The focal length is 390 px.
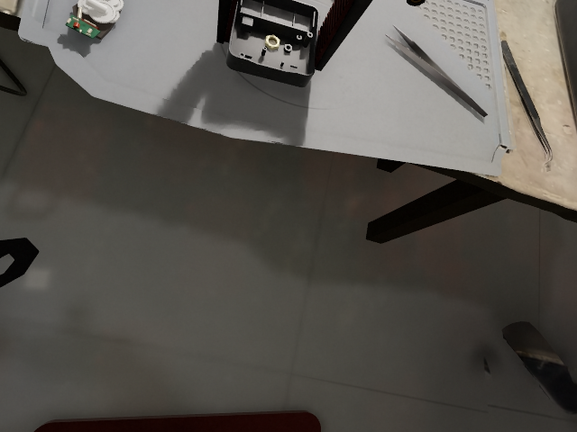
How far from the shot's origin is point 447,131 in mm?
306

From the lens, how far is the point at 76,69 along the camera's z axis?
23.9cm

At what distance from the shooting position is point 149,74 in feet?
0.822

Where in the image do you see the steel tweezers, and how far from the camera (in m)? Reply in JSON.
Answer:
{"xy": [424, 63], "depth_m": 0.310}

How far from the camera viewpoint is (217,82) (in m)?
0.262

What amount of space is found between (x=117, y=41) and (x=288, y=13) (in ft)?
0.371

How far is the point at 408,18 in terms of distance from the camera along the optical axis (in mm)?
324

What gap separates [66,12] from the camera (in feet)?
0.805

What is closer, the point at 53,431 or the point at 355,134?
the point at 355,134

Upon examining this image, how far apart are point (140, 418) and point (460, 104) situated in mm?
655

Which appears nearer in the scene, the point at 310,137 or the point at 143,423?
the point at 310,137

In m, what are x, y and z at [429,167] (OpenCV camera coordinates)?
(0.115, -0.040, 0.317)

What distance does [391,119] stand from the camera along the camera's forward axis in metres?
0.294

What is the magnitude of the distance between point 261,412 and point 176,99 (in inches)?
24.49

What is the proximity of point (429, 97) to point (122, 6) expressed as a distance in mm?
229

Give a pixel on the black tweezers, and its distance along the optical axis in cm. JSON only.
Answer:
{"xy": [535, 121], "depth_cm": 33.1}

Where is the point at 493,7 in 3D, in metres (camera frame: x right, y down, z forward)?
(0.188, -0.191, 0.355)

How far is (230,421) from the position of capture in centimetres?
67.6

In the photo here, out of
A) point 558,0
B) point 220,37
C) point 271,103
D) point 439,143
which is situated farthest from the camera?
point 558,0
